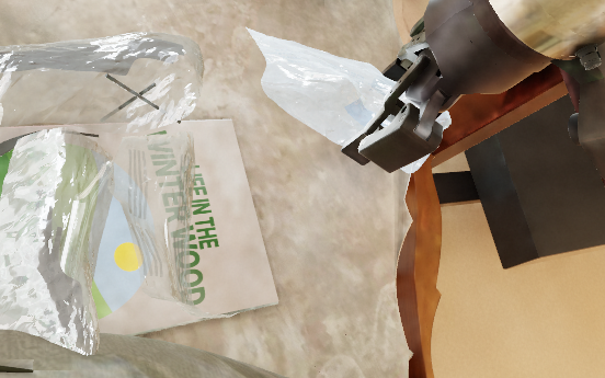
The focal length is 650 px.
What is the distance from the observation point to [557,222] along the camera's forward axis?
1268mm

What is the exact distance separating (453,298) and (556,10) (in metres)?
1.10

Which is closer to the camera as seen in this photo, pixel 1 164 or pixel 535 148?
pixel 1 164

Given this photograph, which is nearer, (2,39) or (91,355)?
(91,355)

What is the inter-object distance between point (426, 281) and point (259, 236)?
1.109 feet

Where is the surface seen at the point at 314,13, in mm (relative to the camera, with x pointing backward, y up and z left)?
(-632, 169, -11)

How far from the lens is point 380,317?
0.55m

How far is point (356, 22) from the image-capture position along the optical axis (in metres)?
0.66

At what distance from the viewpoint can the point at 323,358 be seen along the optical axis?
509 millimetres

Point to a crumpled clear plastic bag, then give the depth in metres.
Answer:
(49,265), 0.368 metres

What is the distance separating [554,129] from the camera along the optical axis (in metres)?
1.37

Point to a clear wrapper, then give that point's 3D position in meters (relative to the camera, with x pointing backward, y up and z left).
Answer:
(157, 208), at (-0.423, -0.013, 0.094)

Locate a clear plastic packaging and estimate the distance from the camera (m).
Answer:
(121, 88), 0.433 m

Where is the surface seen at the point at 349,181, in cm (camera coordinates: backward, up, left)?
(-58.3, 0.7, -4.2)

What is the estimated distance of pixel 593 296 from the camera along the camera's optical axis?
159.2 centimetres

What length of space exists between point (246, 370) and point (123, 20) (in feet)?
0.96

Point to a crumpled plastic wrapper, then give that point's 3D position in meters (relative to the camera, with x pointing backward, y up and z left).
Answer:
[335, 98], at (-0.474, 0.066, -0.024)

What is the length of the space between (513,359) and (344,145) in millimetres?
1065

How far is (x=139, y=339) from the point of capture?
0.38 m

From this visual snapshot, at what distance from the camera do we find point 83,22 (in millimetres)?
501

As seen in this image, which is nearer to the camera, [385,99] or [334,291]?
[385,99]
